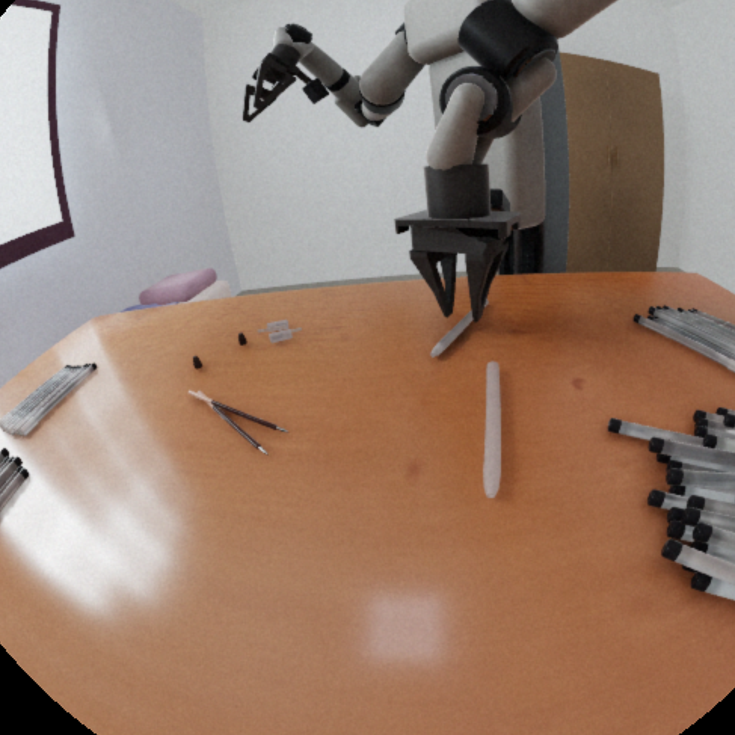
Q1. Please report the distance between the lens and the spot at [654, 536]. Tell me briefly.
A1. About 11.6cm from the camera.

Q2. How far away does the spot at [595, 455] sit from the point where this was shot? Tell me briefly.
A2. 17.2cm, roughly.

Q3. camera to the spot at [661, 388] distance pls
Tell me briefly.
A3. The depth is 20.1cm.

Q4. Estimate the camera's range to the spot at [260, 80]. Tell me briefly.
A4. The camera is 38.5cm from the spot at [260, 80].

